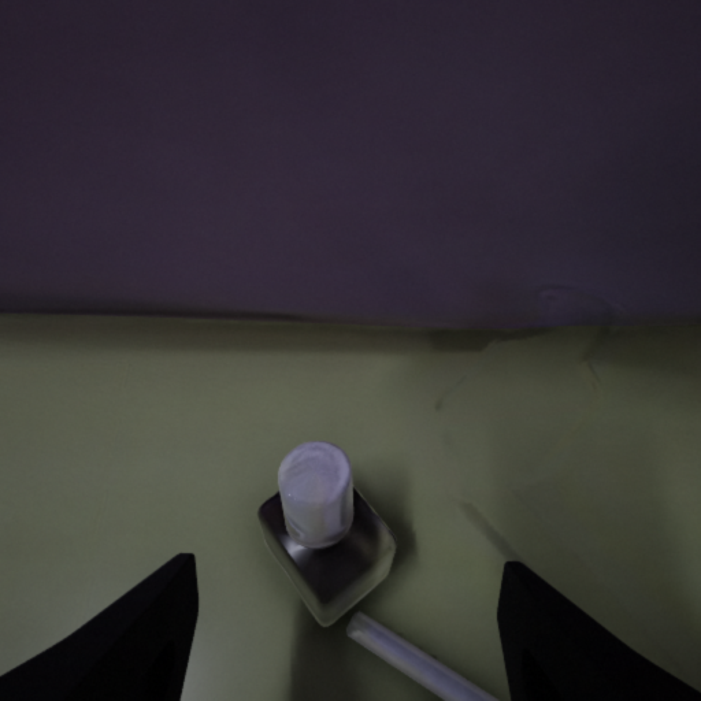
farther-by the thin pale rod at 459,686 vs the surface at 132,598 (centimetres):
6.5
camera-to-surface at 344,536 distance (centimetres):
14.3
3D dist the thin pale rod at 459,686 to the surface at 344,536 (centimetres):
5.2
